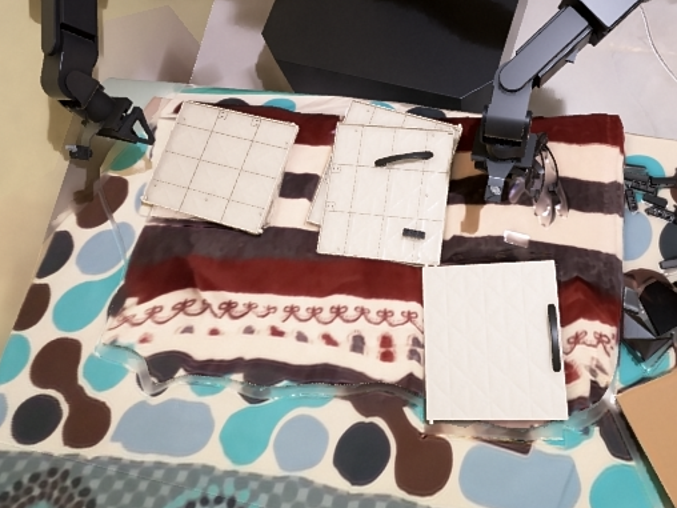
Which object lies further away from the lens, the off-white square panel @ [228, 147] or the white flat panel @ [471, 355]?
1. the off-white square panel 2. the white flat panel
Answer:
1.
Looking at this photo, what's the depth of pixel [184, 223]?
1. 3.92 meters 2. 2.21 meters 3. 0.70 meters 4. 1.24 meters
Answer:
4.
How far away from the viewer does pixel [375, 75] sit?
1. 2.02 meters 2. 1.36 meters
Answer:
2.
Measure how much further back pixel [441, 47] is relative to pixel [57, 59].
1. 0.19 meters 2. 0.35 meters 3. 0.63 meters 4. 1.13 meters
Answer:
2.
